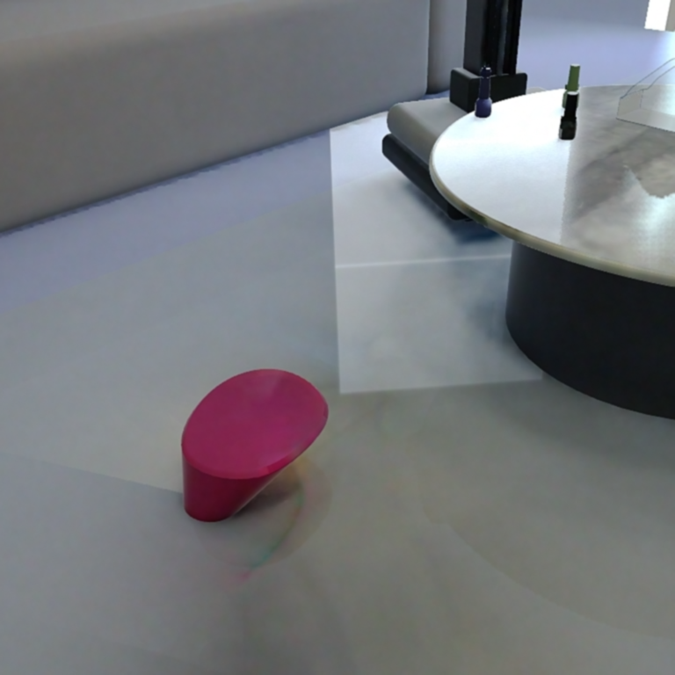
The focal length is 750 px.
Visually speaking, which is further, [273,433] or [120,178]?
[120,178]

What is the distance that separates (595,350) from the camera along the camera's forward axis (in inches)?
46.82

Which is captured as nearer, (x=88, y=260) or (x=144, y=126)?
(x=88, y=260)

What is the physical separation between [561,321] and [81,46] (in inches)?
51.28

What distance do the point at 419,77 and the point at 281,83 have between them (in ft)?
2.023

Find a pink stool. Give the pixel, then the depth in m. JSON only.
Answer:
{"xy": [234, 461], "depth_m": 0.993}

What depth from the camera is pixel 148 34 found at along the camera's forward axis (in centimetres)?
188.5

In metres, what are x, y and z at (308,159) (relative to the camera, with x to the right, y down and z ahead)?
(-0.085, -0.527, 2.230)

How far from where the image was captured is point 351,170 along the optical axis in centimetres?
213.9

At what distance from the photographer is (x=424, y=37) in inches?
100.51

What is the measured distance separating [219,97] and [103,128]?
1.167 ft

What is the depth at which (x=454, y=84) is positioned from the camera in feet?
6.327

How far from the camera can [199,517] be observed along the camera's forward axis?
102.9 centimetres

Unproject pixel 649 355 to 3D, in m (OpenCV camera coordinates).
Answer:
(0.472, 0.027, 1.138)

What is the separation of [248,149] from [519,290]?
1182 mm

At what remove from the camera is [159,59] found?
75.80 inches

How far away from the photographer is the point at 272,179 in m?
2.102
